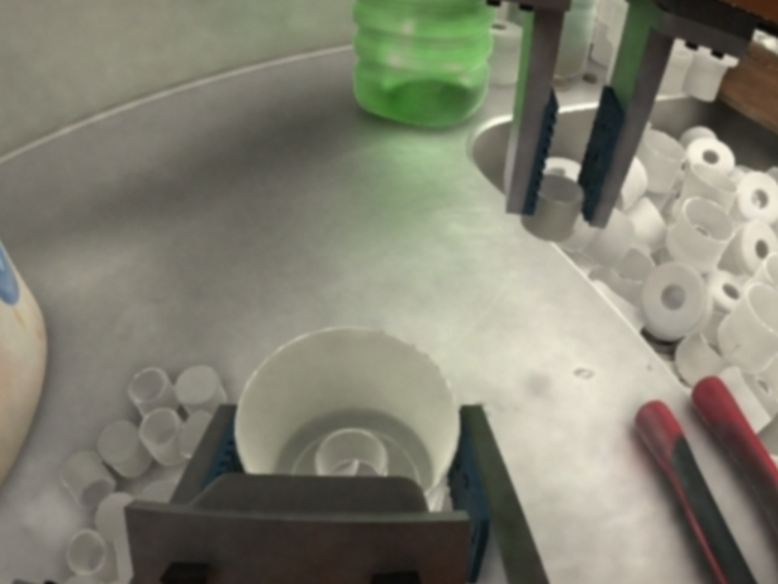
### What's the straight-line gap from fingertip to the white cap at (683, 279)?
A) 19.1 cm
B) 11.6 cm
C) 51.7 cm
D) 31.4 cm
D

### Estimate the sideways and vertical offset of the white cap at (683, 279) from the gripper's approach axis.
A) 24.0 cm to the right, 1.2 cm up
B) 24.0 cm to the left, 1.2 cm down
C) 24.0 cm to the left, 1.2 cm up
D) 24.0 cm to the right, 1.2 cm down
D

